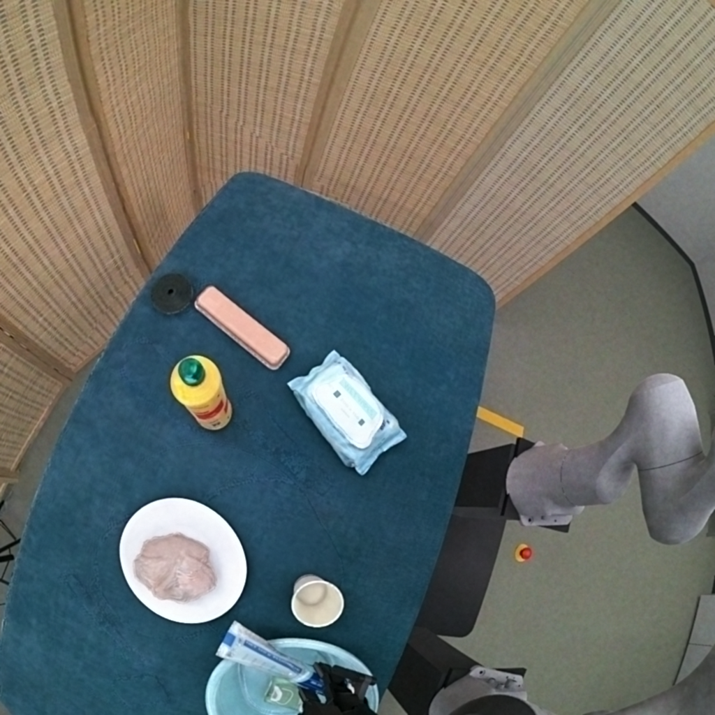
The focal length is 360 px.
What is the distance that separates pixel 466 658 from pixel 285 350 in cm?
79.3

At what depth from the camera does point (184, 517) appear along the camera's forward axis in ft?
1.561

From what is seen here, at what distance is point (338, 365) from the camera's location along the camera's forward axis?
580mm

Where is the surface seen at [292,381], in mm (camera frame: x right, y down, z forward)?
(-108, 40, 581)

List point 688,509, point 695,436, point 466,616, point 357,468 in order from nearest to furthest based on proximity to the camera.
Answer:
point 688,509, point 695,436, point 357,468, point 466,616

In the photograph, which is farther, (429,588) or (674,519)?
(429,588)

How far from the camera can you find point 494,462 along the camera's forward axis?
71.8 centimetres

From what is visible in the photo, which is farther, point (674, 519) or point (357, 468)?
point (357, 468)

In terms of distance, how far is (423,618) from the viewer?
1.037 metres

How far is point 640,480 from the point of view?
377 mm

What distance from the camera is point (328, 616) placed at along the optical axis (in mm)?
426

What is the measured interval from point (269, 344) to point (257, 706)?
2.148 ft

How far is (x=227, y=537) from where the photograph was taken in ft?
1.564

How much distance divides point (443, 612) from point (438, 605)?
0.131 ft

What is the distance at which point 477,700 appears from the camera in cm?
16.7

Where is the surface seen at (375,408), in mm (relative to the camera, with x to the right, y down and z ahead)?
(28, 80, 561)

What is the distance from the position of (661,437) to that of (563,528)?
40.3cm
